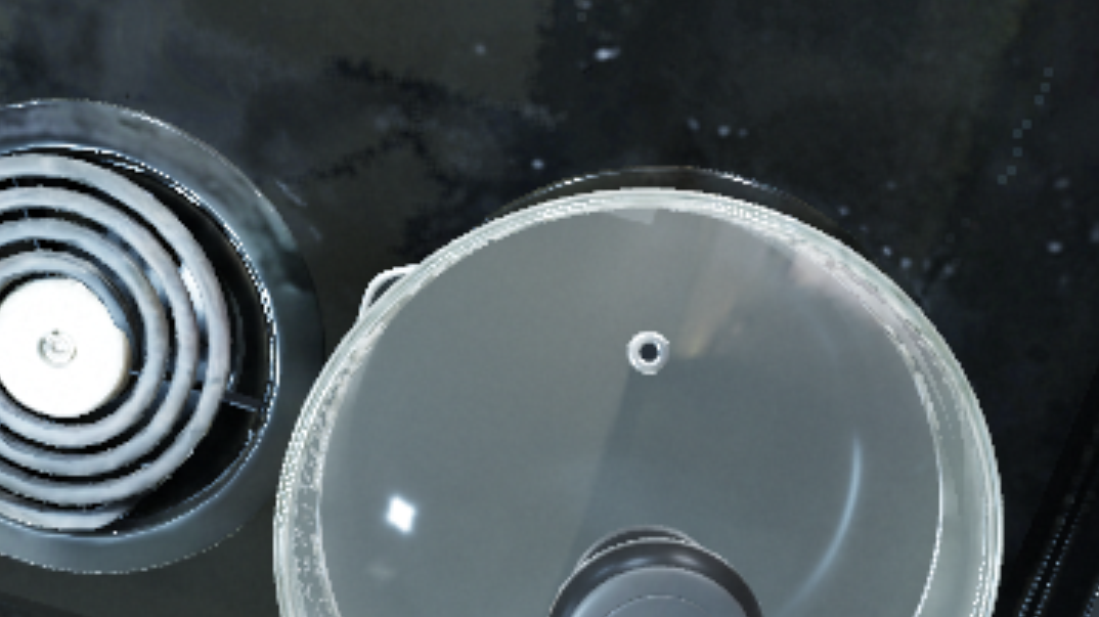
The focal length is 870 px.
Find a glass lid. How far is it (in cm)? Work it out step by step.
Position in the image: (713, 385)
Opposite edges: (273, 537), (1003, 537)
Apparent span = 1003 - 273 = 730 px
Real span ≈ 20.6 cm
Depth = focal length × real span / apparent span = 870 × 20.6 / 730 = 24.6 cm
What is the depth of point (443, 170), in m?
0.336
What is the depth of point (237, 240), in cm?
33.7
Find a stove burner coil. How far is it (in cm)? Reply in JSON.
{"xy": [69, 345], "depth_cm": 33.7}
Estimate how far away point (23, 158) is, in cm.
32.2
